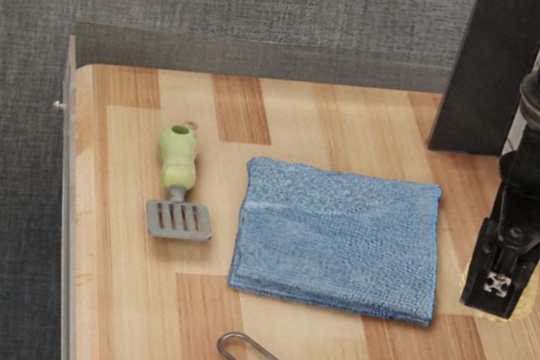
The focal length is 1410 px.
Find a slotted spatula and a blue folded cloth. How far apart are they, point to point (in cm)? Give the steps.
Slotted spatula: pixel (176, 175), depth ≈ 72.9 cm
Blue folded cloth: pixel (327, 232), depth ≈ 73.4 cm
Offset in the image plane ≈ 8.4 cm
Depth offset = 73.4 − 72.9 = 0.5 cm
Total distance = √(offset in the image plane² + depth offset²) = √(8.4² + 0.5²) = 8.4 cm
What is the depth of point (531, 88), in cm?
57.8
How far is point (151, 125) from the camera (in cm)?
78.5
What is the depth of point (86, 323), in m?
0.655
